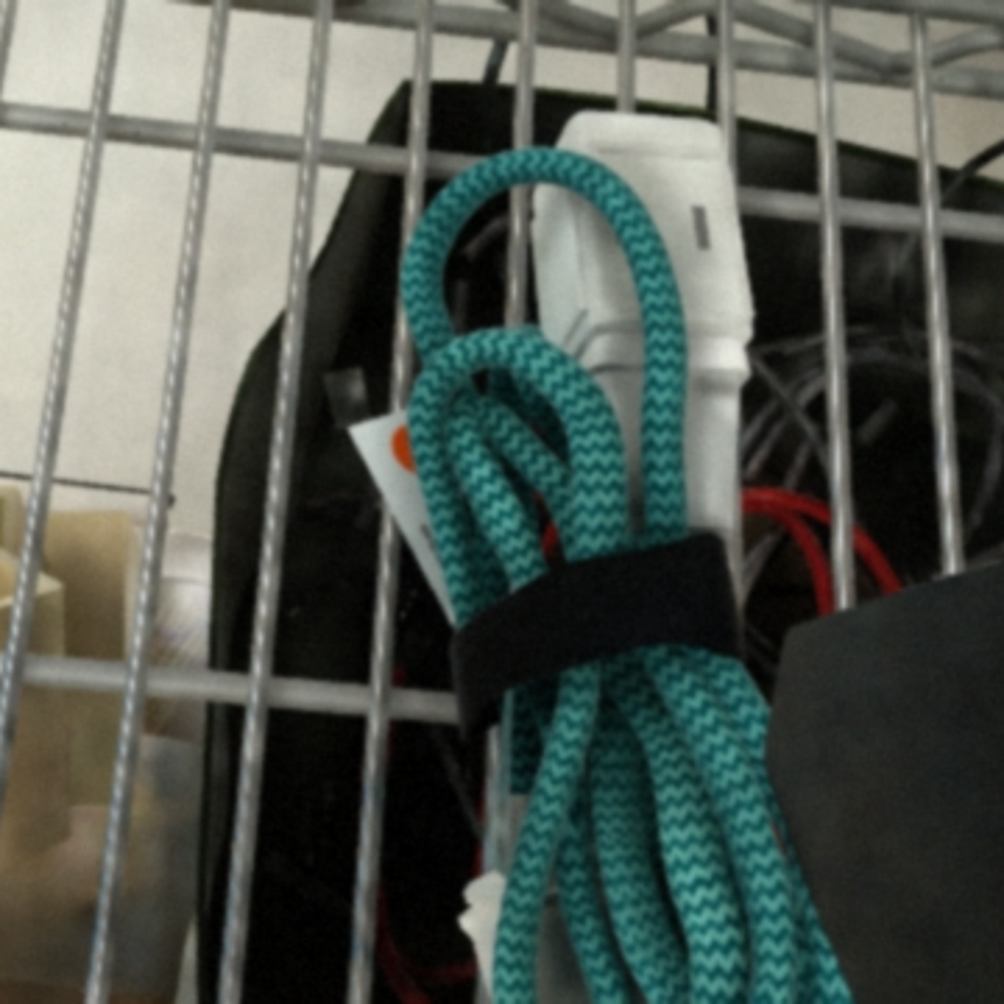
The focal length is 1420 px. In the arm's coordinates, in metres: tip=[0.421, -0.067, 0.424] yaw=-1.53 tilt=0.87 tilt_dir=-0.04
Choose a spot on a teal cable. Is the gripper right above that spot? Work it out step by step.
Teal cable: at (603, 673)
Going straight down, the gripper lands at: (224, 906)
Gap right in the picture ≈ 0.052 m
Gap up in the picture ≈ 0.021 m
Picture right, in the arm's axes = (cos(yaw), sin(yaw)) = (cos(-1.53), sin(-1.53)) = (0.041, -0.999)
Picture up, in the arm's axes = (-sin(yaw), cos(yaw)) = (0.999, 0.041)
Move = gap right * picture right + gap up * picture up = 0.052 * (0.041, -0.999) + 0.021 * (0.999, 0.041) = (0.023, -0.051) m
Goal = tip + move = (0.421, -0.067) + (0.023, -0.051) = (0.444, -0.118) m
Length of the move = sqrt(0.023^2 + (-0.051)^2) = 0.056 m
Lined up (within 0.02 m)? 0.056 >= 0.02, so no
